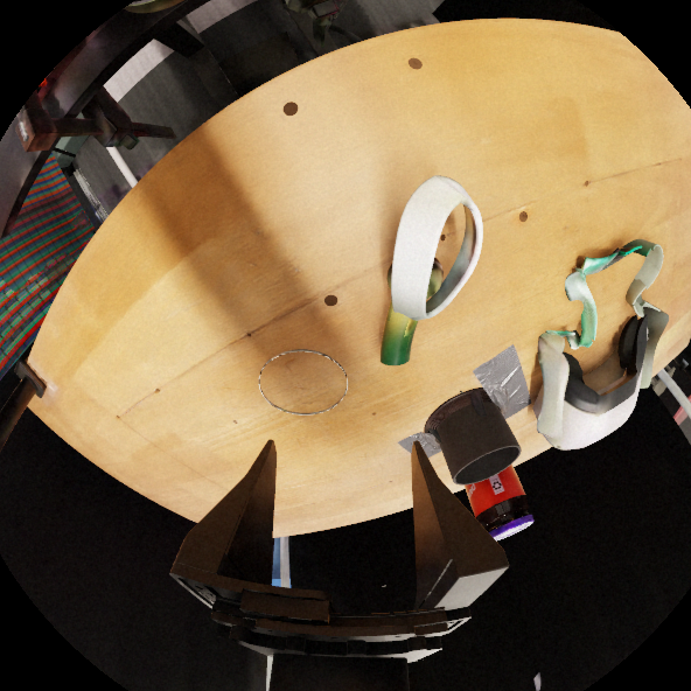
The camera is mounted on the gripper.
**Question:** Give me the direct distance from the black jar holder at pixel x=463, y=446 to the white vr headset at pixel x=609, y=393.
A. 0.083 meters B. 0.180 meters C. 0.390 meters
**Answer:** B. 0.180 meters

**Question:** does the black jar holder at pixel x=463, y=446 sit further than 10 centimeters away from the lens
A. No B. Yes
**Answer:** B. Yes

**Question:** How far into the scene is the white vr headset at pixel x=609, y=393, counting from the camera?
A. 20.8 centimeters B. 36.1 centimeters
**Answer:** A. 20.8 centimeters

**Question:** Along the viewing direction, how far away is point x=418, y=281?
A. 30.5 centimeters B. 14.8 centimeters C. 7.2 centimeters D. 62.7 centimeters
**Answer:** B. 14.8 centimeters

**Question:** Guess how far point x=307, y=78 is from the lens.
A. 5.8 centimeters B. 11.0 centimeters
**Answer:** B. 11.0 centimeters

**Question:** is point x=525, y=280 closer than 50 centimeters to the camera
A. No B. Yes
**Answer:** B. Yes

